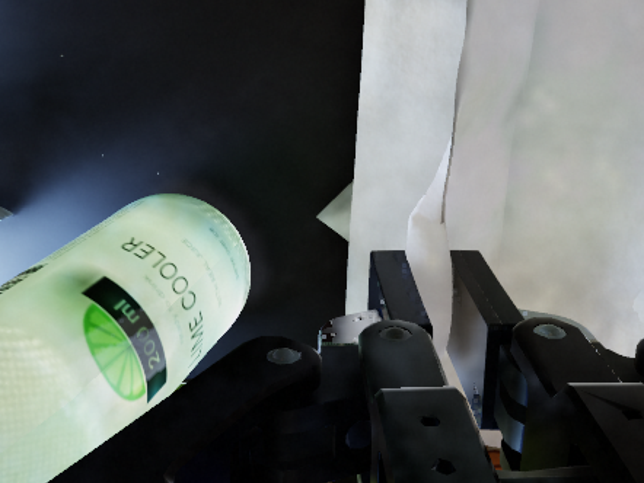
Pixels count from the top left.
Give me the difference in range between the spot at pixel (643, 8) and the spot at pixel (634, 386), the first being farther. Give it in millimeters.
about 74 millimetres

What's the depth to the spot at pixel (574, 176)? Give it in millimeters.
about 197 millimetres

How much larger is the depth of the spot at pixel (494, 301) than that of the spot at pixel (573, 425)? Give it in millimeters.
about 42 millimetres

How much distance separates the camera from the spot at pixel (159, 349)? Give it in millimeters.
about 185 millimetres

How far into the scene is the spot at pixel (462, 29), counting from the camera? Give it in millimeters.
about 196 millimetres

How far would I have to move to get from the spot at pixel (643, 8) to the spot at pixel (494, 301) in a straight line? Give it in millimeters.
about 84 millimetres

